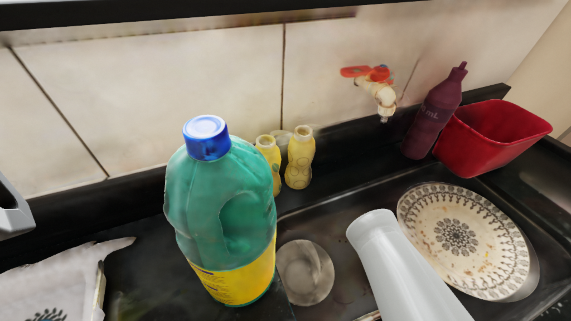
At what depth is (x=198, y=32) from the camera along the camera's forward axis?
0.29 m

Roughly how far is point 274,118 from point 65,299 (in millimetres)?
409

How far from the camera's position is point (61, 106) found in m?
0.29

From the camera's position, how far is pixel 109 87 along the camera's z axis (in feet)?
0.97

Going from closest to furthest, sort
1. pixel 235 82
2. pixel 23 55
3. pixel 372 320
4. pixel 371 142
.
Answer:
1. pixel 23 55
2. pixel 235 82
3. pixel 372 320
4. pixel 371 142

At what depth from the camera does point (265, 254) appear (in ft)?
0.85

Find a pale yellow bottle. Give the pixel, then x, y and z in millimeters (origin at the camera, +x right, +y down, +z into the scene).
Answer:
(301,163), at (31, 5, 440)

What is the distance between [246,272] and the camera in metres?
0.25

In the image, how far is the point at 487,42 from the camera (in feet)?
1.75

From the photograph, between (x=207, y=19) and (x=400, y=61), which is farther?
(x=400, y=61)

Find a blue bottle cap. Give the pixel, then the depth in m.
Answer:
(207, 142), 0.166 m

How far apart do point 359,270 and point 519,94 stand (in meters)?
0.85

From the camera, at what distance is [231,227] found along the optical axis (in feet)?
0.75

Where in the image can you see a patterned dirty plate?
(438, 231)

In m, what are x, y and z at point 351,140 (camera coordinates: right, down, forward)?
(0.150, -0.045, 0.532)

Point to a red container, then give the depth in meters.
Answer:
(516, 129), 0.558 meters

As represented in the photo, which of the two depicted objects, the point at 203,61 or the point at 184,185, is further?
the point at 203,61

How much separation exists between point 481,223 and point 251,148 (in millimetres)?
609

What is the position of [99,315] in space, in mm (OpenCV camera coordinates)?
(-231, 193, 291)

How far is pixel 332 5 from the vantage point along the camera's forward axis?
30.6 cm

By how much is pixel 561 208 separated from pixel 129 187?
0.84 m
